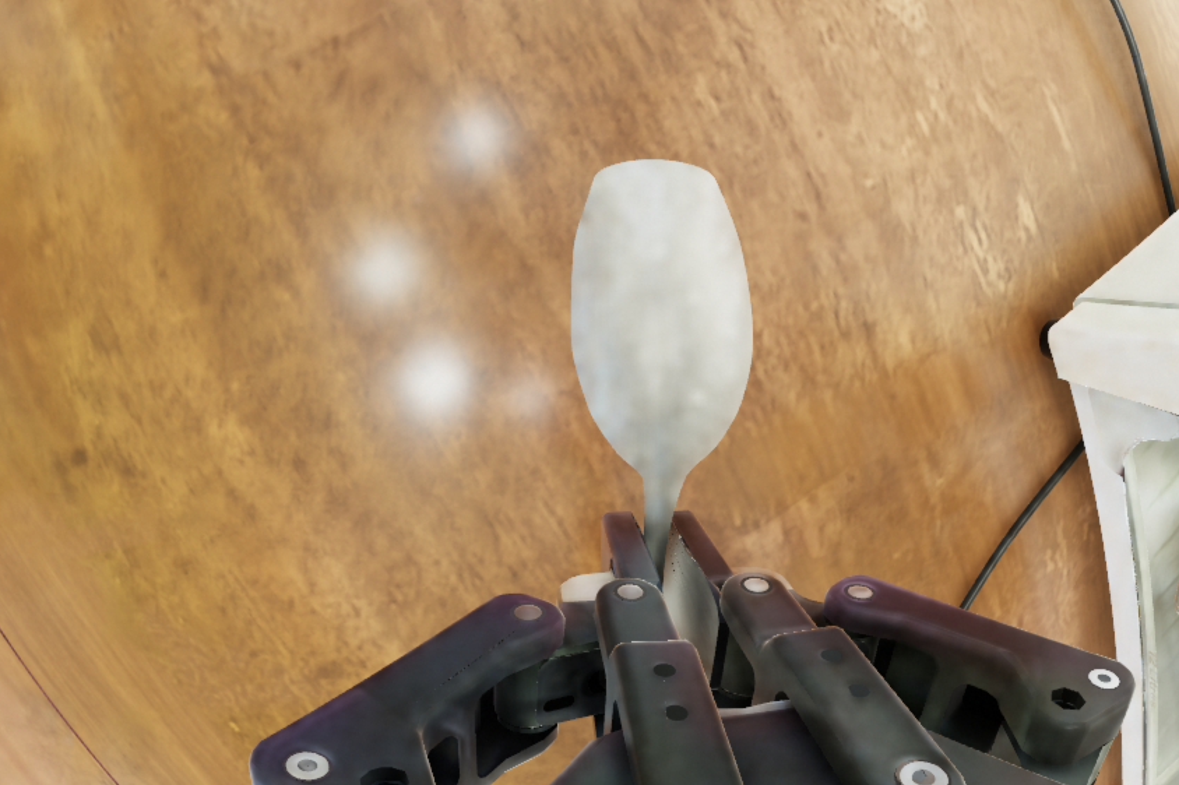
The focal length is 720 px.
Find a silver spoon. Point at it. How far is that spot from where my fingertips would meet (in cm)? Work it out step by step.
Where the fingertips would meet: at (644, 550), depth ~ 16.4 cm
Silver spoon: at (640, 348), depth ~ 13.4 cm
Ahead = object depth - fingertip depth = 13.4 - 16.4 = -3.0 cm
Right of the fingertips ~ -0.7 cm
Down from the fingertips ~ -4.8 cm
Straight-line distance = sqrt(ahead**2 + right**2 + down**2) = sqrt((-3.0)**2 + (-0.7)**2 + (-4.8)**2) = 5.7 cm
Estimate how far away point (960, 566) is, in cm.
22.0
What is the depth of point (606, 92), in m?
0.198
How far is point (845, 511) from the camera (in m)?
0.216
